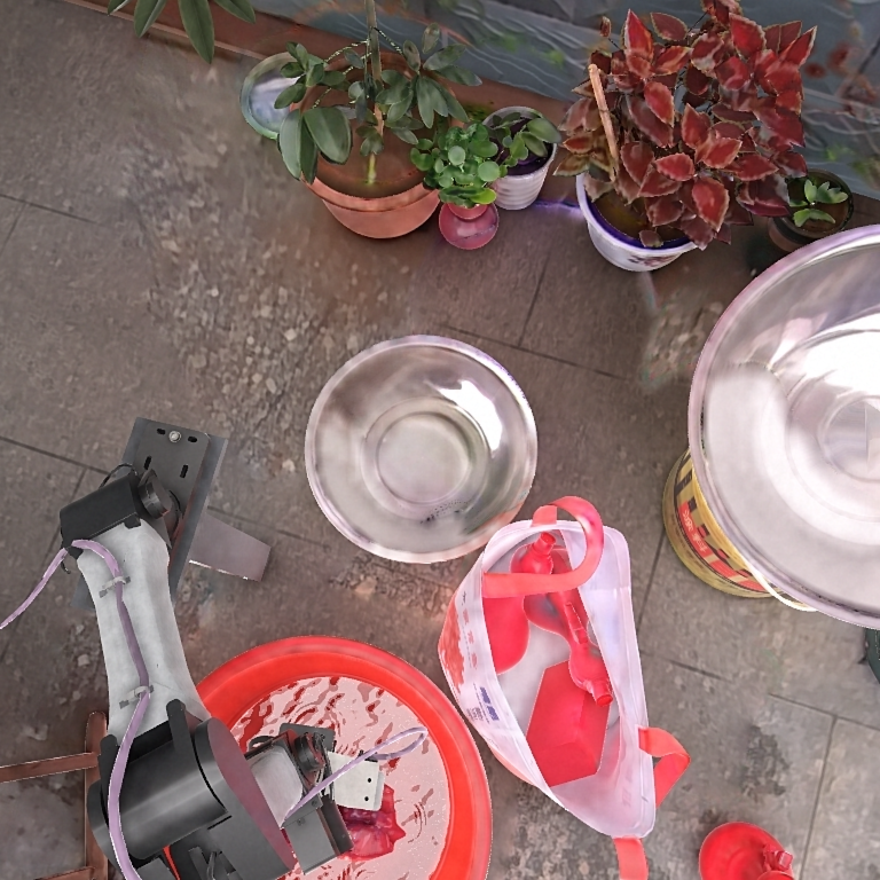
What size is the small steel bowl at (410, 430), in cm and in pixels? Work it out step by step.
True size: about 34.5 cm
Edges: (304, 449), (537, 449)
Apparent size = 537 - 304 = 233 px
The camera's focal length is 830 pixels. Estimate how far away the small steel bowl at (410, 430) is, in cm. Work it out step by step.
Depth = focal length * true size / apparent size = 830 * 34.5 / 233 = 122.9 cm
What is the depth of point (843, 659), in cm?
122.4
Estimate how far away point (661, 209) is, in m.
1.136
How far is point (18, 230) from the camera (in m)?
1.456
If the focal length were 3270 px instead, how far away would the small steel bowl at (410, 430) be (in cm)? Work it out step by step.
Depth = focal length * true size / apparent size = 3270 * 34.5 / 233 = 484.2 cm
